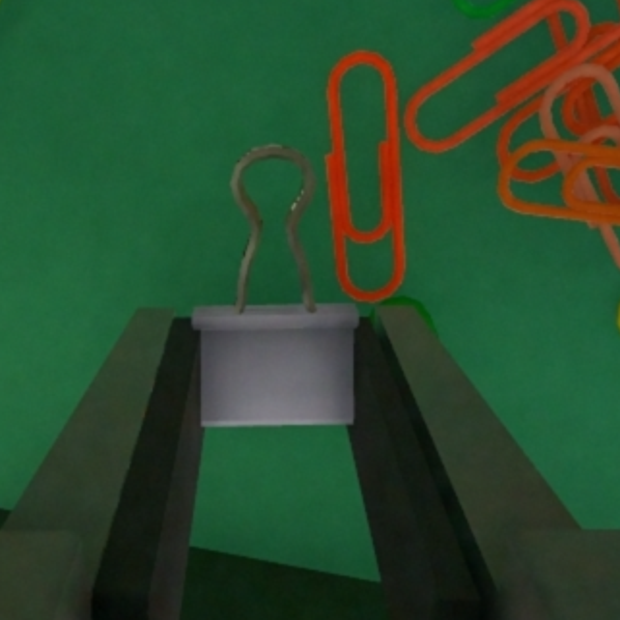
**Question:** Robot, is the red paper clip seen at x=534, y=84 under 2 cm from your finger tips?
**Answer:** No

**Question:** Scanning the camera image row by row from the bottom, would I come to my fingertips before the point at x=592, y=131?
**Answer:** Yes

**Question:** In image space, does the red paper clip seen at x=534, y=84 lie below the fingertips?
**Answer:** No

